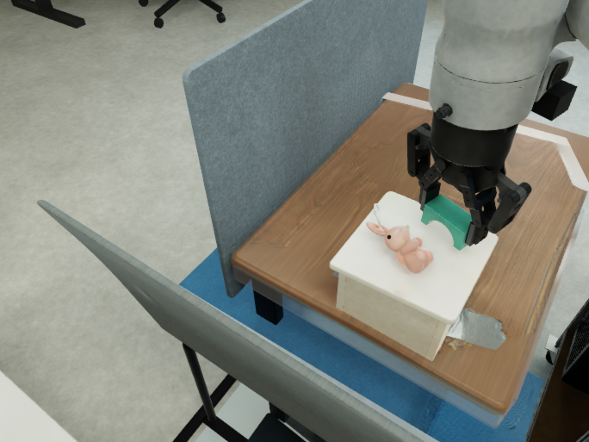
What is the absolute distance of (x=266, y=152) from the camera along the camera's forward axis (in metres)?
0.671

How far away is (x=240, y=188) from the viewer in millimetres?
652

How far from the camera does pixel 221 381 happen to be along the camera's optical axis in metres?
1.251

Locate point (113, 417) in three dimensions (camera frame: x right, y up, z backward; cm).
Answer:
(-45.8, -49.6, -119.0)

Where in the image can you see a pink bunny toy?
[412, 257]

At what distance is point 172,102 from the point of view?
2.212 m

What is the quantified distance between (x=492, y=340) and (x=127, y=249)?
128.5 centimetres

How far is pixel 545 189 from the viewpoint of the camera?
0.769 meters

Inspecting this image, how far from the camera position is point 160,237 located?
1615 mm

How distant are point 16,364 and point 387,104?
3.915ft

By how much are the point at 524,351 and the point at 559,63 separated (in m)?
0.343

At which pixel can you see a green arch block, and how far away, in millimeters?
(457, 219), 527 millimeters

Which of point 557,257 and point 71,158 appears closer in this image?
point 557,257

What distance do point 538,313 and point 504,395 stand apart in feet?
0.436

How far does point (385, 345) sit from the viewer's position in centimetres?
58.6

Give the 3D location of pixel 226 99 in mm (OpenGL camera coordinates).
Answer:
(-79, 142, -549)

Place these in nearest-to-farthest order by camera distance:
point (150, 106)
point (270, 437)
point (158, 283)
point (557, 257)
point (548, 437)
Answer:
point (158, 283) → point (557, 257) → point (548, 437) → point (270, 437) → point (150, 106)

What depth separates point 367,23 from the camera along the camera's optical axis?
2.544ft

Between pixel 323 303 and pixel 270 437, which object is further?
pixel 270 437
